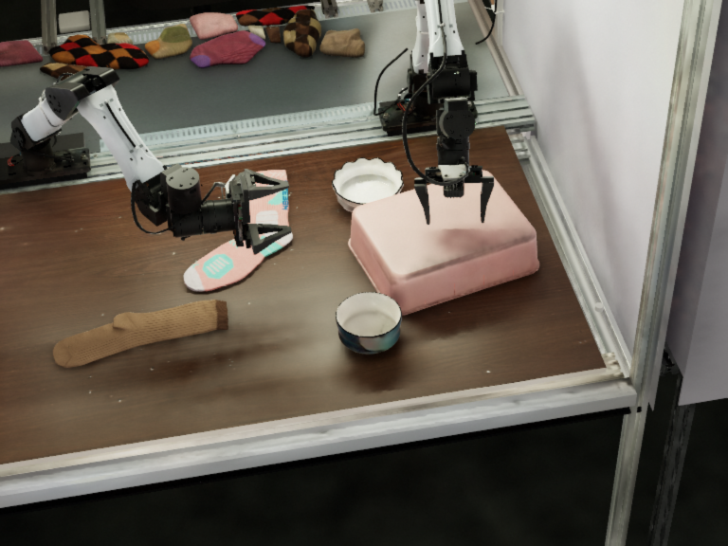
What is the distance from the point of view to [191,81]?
3.050 meters

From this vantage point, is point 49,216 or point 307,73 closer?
point 49,216

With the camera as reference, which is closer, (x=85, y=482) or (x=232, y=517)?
(x=85, y=482)

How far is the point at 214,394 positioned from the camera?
238.7cm

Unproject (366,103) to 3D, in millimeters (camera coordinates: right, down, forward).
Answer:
(5, -360, 2972)

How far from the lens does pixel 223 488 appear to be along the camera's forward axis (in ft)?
10.482

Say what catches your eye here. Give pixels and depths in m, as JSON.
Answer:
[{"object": "checkered sock", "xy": [131, 54], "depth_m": 3.088}, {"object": "brown sock", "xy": [155, 324], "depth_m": 2.508}, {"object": "dusky pink sock", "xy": [23, 52], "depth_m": 3.112}, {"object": "plum ankle sock", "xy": [232, 52], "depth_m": 3.099}]

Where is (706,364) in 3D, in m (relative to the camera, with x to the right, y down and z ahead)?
(0.581, 0.155, 2.368)

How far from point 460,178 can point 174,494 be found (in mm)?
1196

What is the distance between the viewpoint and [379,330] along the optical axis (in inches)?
97.44

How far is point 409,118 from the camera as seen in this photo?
9.479ft

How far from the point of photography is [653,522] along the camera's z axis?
2707mm

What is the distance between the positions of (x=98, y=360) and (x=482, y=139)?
930 millimetres

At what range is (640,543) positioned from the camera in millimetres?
3050

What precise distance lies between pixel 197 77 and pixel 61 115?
0.611 m

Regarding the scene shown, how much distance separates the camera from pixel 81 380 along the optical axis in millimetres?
2420

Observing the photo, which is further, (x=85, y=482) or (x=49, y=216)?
(x=49, y=216)

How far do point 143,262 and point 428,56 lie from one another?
66.2 centimetres
